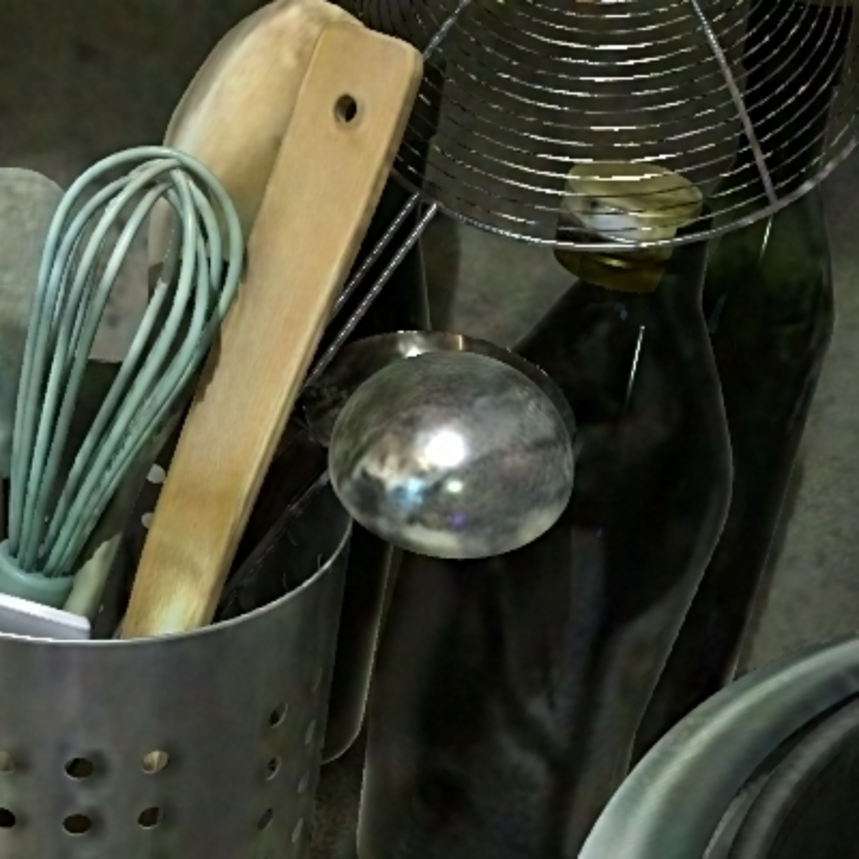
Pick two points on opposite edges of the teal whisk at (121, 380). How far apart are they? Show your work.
Actual span ≈ 3.7 cm
Opposite edges: (23, 352), (177, 396)
Apparent span = √((177 - 23)² + (396 - 352)²) = 160 px
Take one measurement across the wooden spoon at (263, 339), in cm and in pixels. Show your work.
Actual span ≈ 2.4 cm
Opposite edges: (221, 325), (313, 357)
Apparent span = √((313 - 221)² + (357 - 325)²) = 97 px
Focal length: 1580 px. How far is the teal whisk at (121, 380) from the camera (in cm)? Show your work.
Depth = focal length · actual span / apparent span = 1580 · 3.7 / 160 = 36.5 cm
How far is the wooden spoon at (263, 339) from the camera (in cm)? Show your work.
Depth = focal length · actual span / apparent span = 1580 · 2.4 / 97 = 39.1 cm
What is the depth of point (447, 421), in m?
0.35
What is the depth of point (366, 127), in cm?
35.6
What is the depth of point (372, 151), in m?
0.36
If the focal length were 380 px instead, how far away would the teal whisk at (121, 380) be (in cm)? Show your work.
Depth = focal length · actual span / apparent span = 380 · 3.7 / 160 = 8.8 cm
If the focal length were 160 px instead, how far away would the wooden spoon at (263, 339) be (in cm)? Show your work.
Depth = focal length · actual span / apparent span = 160 · 2.4 / 97 = 4.0 cm
